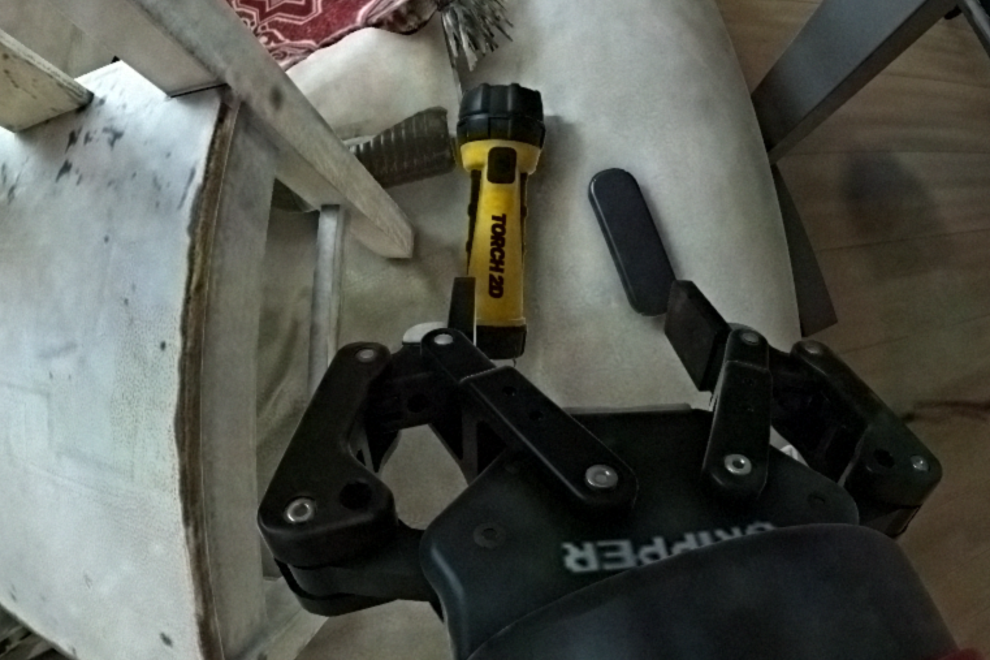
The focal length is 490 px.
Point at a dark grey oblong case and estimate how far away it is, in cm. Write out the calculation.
Position in the image: (626, 247)
Edges: (605, 169), (662, 314)
Apparent size = sqrt((662 - 605)**2 + (314 - 169)**2) = 156 px
Actual size ~ 11.2 cm
Depth = focal length * actual size / apparent size = 490 * 11.2 / 156 = 35.2 cm
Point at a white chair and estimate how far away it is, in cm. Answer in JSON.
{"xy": [69, 356], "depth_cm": 14.1}
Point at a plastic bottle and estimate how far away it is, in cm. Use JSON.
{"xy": [427, 156], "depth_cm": 37.4}
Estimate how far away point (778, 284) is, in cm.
36.4
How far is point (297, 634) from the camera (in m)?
0.208
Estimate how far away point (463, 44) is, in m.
0.354
